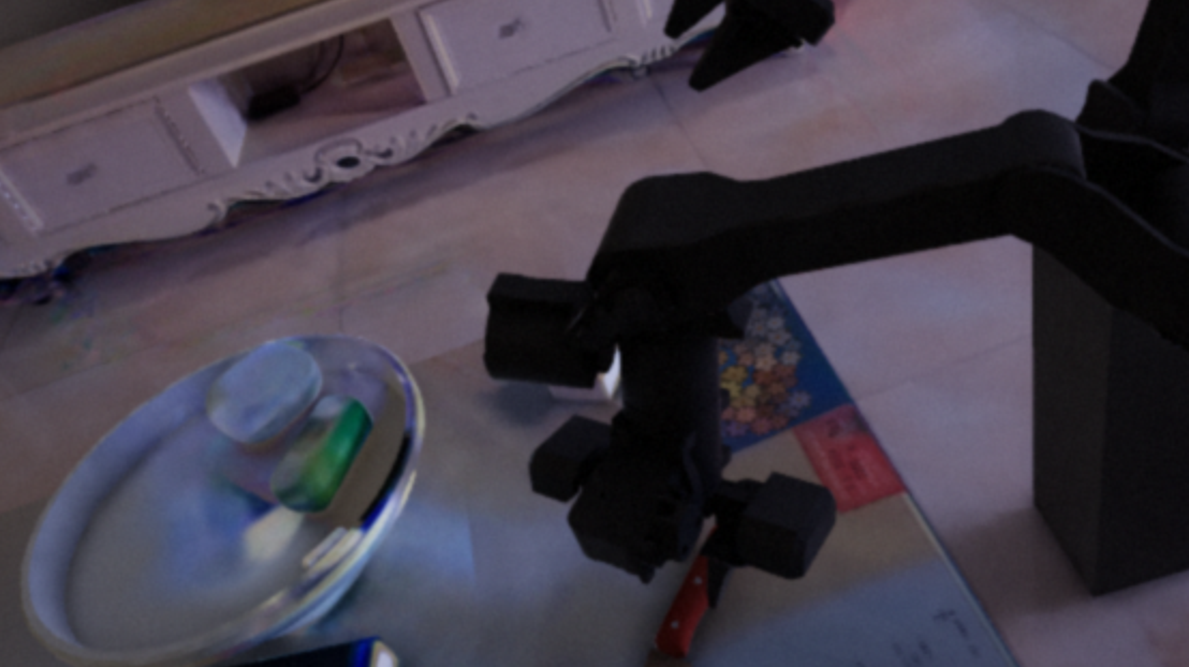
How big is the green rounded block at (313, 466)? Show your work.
Real size ≈ 9.7 cm
Endpoints: (289, 510), (354, 396)
Size in pixels = sqrt((354 - 289)^2 + (510 - 396)^2) = 131 px
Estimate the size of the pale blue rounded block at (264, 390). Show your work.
Real size ≈ 9.1 cm
Endpoints: (220, 430), (306, 353)
Size in pixels = sqrt((306 - 220)^2 + (430 - 353)^2) = 115 px
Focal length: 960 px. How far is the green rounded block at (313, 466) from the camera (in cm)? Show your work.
Depth = focal length * real size / size in pixels = 960 * 9.7 / 131 = 71.1 cm
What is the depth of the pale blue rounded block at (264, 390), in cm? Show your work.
Depth = focal length * real size / size in pixels = 960 * 9.1 / 115 = 76.0 cm
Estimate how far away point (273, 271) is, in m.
2.100
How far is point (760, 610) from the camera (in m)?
0.637
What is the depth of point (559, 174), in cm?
210.2
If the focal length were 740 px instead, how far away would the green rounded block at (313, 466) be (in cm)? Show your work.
Depth = focal length * real size / size in pixels = 740 * 9.7 / 131 = 54.8 cm
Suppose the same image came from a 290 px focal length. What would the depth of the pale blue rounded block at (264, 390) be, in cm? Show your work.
Depth = focal length * real size / size in pixels = 290 * 9.1 / 115 = 22.9 cm
